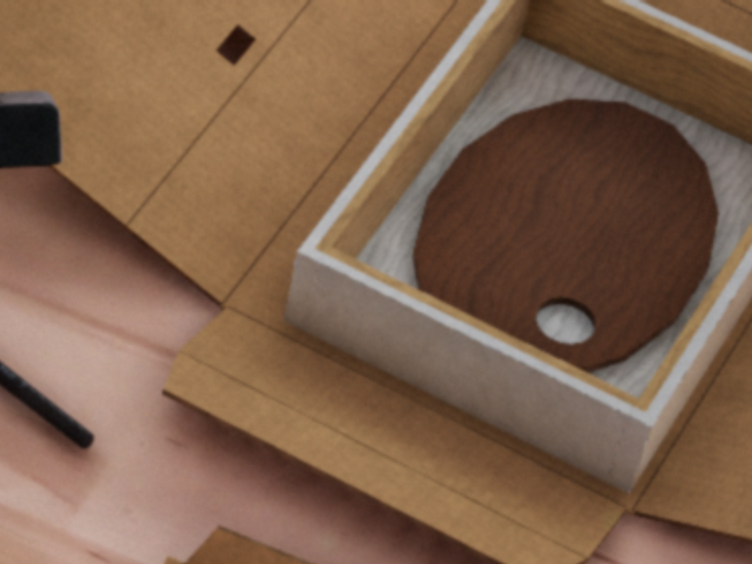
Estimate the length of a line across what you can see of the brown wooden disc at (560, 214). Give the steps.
Real span: about 11.3 cm
Edges: (454, 161), (699, 283)
Span in the image = sqrt((699 - 454)^2 + (283 - 161)^2) = 274 px
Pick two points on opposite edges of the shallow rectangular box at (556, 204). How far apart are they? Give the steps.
Real span: about 15.8 cm
Edges: (395, 123), (749, 301)
Span in the image = sqrt((749 - 395)^2 + (301 - 123)^2) = 396 px
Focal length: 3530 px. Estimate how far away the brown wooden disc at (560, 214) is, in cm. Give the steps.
Depth = focal length * real span / span in the image = 3530 * 11.3 / 274 = 145.6 cm
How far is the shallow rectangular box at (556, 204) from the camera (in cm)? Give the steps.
Depth = focal length * real span / span in the image = 3530 * 15.8 / 396 = 140.8 cm
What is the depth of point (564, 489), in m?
1.364
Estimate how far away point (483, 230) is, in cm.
143.9
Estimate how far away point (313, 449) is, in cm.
133.7
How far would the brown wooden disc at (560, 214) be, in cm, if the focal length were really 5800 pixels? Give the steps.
Depth = focal length * real span / span in the image = 5800 * 11.3 / 274 = 239.2 cm
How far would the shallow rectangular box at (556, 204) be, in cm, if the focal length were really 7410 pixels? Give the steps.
Depth = focal length * real span / span in the image = 7410 * 15.8 / 396 = 295.7 cm
